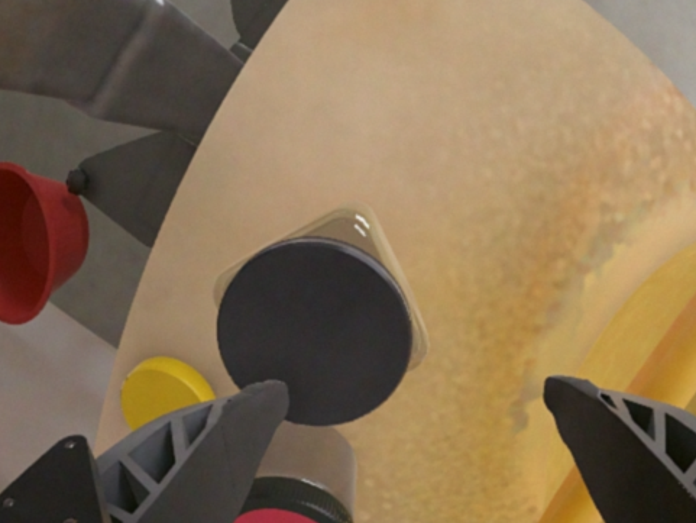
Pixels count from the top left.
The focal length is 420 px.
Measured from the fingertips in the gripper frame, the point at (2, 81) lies twenty-four centimetres left, sixteen centimetres up and seven centimetres forward.
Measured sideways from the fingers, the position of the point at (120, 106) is twenty-four centimetres left.
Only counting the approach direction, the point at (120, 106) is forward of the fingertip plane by twenty-one centimetres.
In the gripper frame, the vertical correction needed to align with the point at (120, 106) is fifteen centimetres up.
